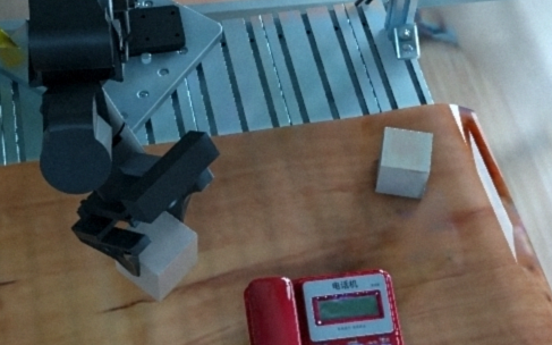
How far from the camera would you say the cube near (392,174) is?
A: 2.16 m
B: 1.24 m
B: 1.24 m
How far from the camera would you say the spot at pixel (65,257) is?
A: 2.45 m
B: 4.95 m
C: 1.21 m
C: 1.21 m
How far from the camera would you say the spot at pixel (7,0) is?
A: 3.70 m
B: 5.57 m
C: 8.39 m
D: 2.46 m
D: 2.46 m
